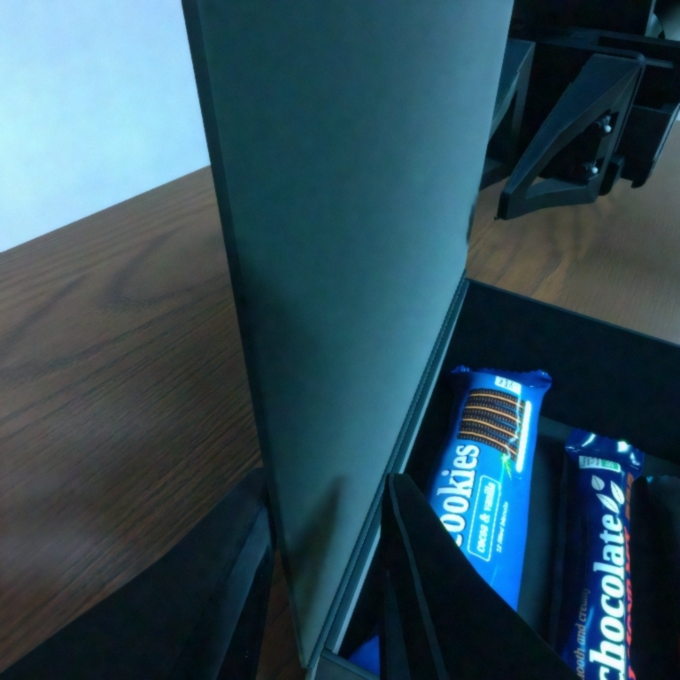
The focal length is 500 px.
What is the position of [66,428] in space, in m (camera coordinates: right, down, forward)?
(-0.145, 0.047, 0.266)

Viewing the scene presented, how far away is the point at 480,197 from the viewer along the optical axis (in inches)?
20.13

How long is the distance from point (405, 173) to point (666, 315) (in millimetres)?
387

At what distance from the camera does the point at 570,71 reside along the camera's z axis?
228mm

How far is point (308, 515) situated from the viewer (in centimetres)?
9.4

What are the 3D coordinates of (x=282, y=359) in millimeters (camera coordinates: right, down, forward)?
(-7, 3, 64)

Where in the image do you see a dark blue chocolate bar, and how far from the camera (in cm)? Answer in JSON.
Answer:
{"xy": [584, 565], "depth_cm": 21.8}

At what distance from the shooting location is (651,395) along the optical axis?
0.871 feet

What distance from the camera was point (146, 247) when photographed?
0.390m

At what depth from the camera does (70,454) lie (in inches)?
10.04

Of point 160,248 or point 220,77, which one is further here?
point 160,248

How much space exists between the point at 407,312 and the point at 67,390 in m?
0.229

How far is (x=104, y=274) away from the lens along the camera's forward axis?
360 millimetres

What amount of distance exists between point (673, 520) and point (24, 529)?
0.301 metres

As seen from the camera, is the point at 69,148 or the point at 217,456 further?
the point at 69,148

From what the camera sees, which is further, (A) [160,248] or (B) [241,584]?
(A) [160,248]

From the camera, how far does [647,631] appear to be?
21.9 cm
